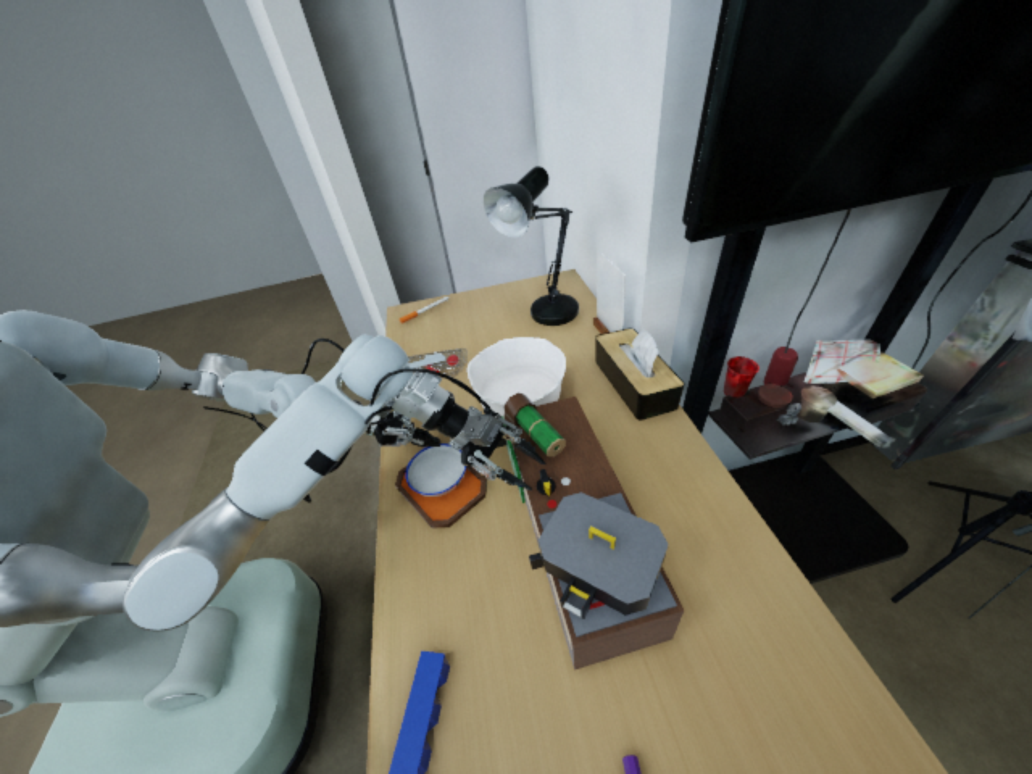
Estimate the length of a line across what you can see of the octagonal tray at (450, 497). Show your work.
Real size ≈ 16.1 cm
Opposite edges: (405, 497), (485, 497)
Size in the image = 485 - 405 = 80 px
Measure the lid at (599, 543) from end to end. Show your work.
Real size ≈ 15.2 cm
Opposite edges: (551, 519), (657, 572)
Size in the image = √((657 - 551)² + (572 - 519)²) = 119 px
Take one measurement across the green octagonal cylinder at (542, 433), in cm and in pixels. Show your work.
Real size ≈ 10.5 cm
Opposite edges: (521, 410), (560, 453)
Size in the image = √((560 - 521)² + (453 - 410)²) = 58 px
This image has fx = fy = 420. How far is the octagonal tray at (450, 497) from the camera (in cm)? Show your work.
Depth = focal length · real size / size in the image = 420 · 16.1 / 80 = 84.5 cm
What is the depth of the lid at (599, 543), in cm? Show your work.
Depth = focal length · real size / size in the image = 420 · 15.2 / 119 = 53.6 cm
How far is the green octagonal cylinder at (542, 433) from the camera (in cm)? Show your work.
Depth = focal length · real size / size in the image = 420 · 10.5 / 58 = 76.0 cm
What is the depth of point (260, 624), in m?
1.16
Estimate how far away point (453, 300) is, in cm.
140.6
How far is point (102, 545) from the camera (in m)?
0.70
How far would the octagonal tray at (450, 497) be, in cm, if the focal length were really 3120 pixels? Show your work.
Depth = focal length · real size / size in the image = 3120 · 16.1 / 80 = 627.9 cm
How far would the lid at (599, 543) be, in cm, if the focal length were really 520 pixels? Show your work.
Depth = focal length · real size / size in the image = 520 · 15.2 / 119 = 66.4 cm
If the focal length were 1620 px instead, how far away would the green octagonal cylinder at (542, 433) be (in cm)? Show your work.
Depth = focal length · real size / size in the image = 1620 · 10.5 / 58 = 293.3 cm
